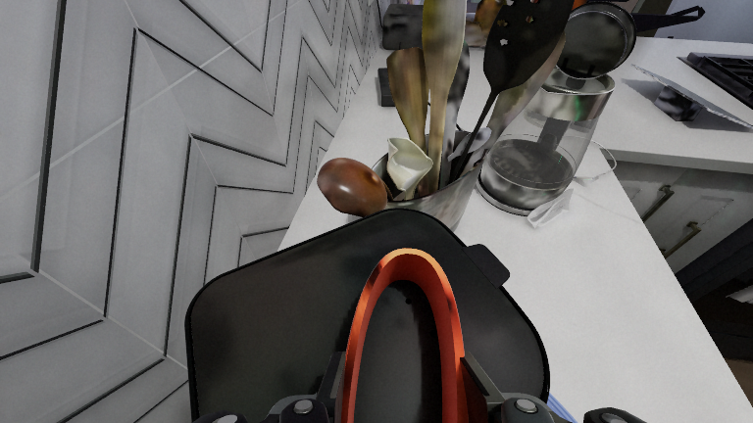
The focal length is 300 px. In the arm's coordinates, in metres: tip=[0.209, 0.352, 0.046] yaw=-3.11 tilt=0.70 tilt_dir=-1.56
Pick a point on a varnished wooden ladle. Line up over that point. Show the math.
Varnished wooden ladle: at (349, 176)
Spot straight below the gripper: (398, 382)
Gap right in the image ~ -0.033 m
Gap up in the image ~ 0.168 m
Image right, in the arm's axes = (cos(yaw), sin(yaw)) = (cos(-3.11), sin(-3.11)) = (-1.000, -0.032)
Image up, in the arm's axes = (-sin(yaw), cos(yaw)) = (0.032, -1.000)
Move = gap right * image right + gap up * image up = -0.033 * (-1.000, -0.032) + 0.168 * (0.032, -1.000) = (0.038, -0.167) m
Goal = tip + move = (0.209, 0.352) + (0.038, -0.167) = (0.247, 0.185) m
Distance to move = sqrt(0.038**2 + (-0.167)**2) = 0.171 m
Lined up before the move (within 0.02 m)? 0.171 >= 0.02, so no
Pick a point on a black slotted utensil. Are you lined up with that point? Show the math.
Black slotted utensil: at (520, 48)
Spot straight below the gripper: (398, 382)
Gap right in the image ~ 0.160 m
Gap up in the image ~ 0.343 m
Image right, in the arm's axes = (cos(yaw), sin(yaw)) = (cos(-3.11), sin(-3.11)) = (-1.000, -0.032)
Image up, in the arm's axes = (-sin(yaw), cos(yaw)) = (0.032, -1.000)
Move = gap right * image right + gap up * image up = 0.160 * (-1.000, -0.032) + 0.343 * (0.032, -1.000) = (-0.149, -0.348) m
Goal = tip + move = (0.209, 0.352) + (-0.149, -0.348) = (0.060, 0.004) m
Distance to move = sqrt((-0.149)**2 + (-0.348)**2) = 0.379 m
Lined up (within 0.02 m)? 0.379 >= 0.02, so no
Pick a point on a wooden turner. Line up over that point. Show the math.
Wooden turner: at (413, 106)
Spot straight below the gripper: (398, 382)
Gap right in the image ~ 0.041 m
Gap up in the image ~ 0.336 m
Image right, in the arm's axes = (cos(yaw), sin(yaw)) = (cos(-3.11), sin(-3.11)) = (-1.000, -0.032)
Image up, in the arm's axes = (-sin(yaw), cos(yaw)) = (0.032, -1.000)
Move = gap right * image right + gap up * image up = 0.041 * (-1.000, -0.032) + 0.336 * (0.032, -1.000) = (-0.030, -0.337) m
Goal = tip + move = (0.209, 0.352) + (-0.030, -0.337) = (0.179, 0.015) m
Distance to move = sqrt((-0.030)**2 + (-0.337)**2) = 0.338 m
Lined up before the move (within 0.02 m)? 0.338 >= 0.02, so no
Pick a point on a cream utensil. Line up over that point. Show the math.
Cream utensil: at (402, 163)
Spot straight below the gripper: (398, 382)
Gap right in the image ~ 0.028 m
Gap up in the image ~ 0.290 m
Image right, in the arm's axes = (cos(yaw), sin(yaw)) = (cos(-3.11), sin(-3.11)) = (-1.000, -0.032)
Image up, in the arm's axes = (-sin(yaw), cos(yaw)) = (0.032, -1.000)
Move = gap right * image right + gap up * image up = 0.028 * (-1.000, -0.032) + 0.290 * (0.032, -1.000) = (-0.019, -0.291) m
Goal = tip + move = (0.209, 0.352) + (-0.019, -0.291) = (0.190, 0.061) m
Distance to move = sqrt((-0.019)**2 + (-0.291)**2) = 0.292 m
Lined up before the move (within 0.02 m)? 0.292 >= 0.02, so no
